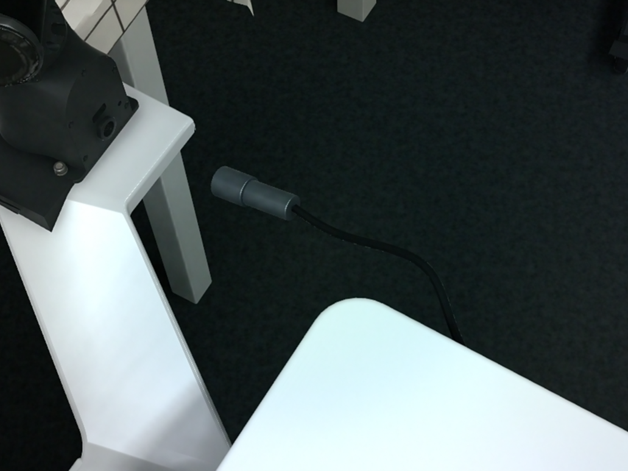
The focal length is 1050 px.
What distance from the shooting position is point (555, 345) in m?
1.484

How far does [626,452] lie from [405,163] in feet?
3.576

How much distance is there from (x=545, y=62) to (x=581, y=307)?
1.462ft

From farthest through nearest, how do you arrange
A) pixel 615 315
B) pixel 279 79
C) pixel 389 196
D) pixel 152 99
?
1. pixel 279 79
2. pixel 389 196
3. pixel 615 315
4. pixel 152 99

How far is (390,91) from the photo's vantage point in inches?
67.37

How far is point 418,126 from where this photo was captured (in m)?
1.675

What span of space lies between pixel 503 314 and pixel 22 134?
936mm

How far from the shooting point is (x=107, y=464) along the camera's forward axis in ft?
2.361

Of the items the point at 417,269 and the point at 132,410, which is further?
the point at 417,269

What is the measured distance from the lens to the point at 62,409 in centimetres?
145.5

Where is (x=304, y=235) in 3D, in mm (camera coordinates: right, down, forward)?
(-14, -1, 1583)

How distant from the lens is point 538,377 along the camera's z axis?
146.0cm

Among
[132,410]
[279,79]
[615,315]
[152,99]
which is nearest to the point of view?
[132,410]

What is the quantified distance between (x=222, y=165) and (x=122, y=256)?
3.061 ft

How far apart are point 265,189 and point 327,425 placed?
18.6 cm

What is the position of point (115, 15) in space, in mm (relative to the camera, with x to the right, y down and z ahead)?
(-167, -186, 888)

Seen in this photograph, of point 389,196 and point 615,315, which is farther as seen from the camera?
point 389,196

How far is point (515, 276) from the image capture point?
1.539 metres

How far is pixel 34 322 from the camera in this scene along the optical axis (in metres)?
1.522

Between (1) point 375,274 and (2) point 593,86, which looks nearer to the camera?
(1) point 375,274

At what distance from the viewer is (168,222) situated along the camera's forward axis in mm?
1332

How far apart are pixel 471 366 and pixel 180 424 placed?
21.9cm

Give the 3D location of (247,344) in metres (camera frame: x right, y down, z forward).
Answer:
(-0.094, 0.154, 1.497)
